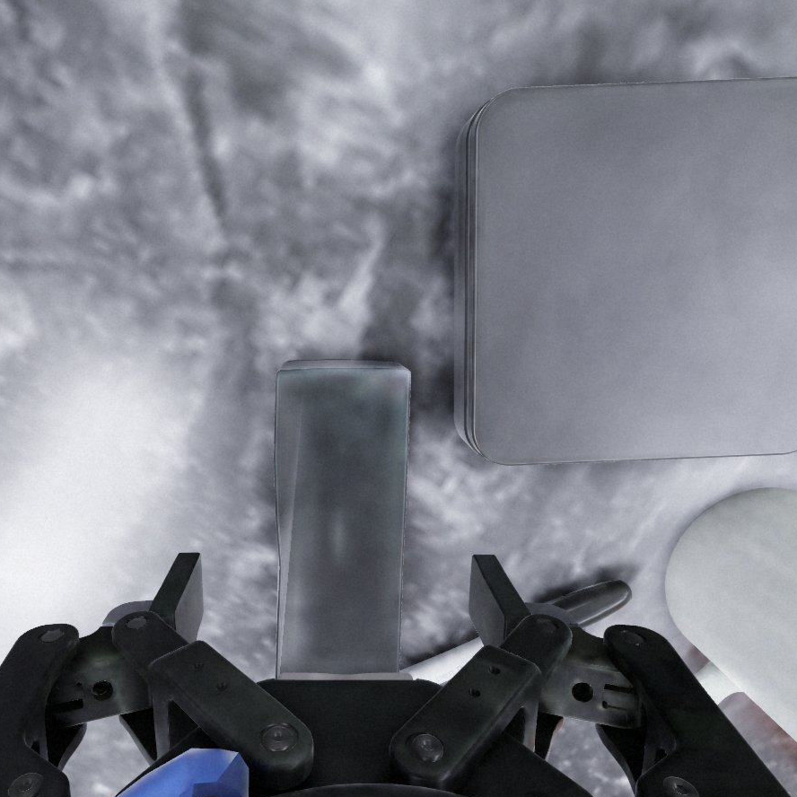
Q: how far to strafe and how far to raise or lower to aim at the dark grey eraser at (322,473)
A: Left: 0.4 centimeters and up: 3.0 centimeters.
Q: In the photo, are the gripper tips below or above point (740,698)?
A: Above.
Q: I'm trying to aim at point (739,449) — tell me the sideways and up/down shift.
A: Right: 14.6 centimeters and up: 3.8 centimeters.
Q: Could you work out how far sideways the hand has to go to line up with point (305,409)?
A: Left: 1.0 centimeters.
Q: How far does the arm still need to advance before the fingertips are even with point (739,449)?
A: 1.3 centimeters.
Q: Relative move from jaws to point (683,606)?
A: Right: 14.3 centimeters, down: 3.2 centimeters and forward: 2.6 centimeters.
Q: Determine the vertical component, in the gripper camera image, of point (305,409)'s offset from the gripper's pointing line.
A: Up: 5.3 centimeters.
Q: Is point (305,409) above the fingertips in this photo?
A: Yes.
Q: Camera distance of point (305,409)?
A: 20.0 centimeters.
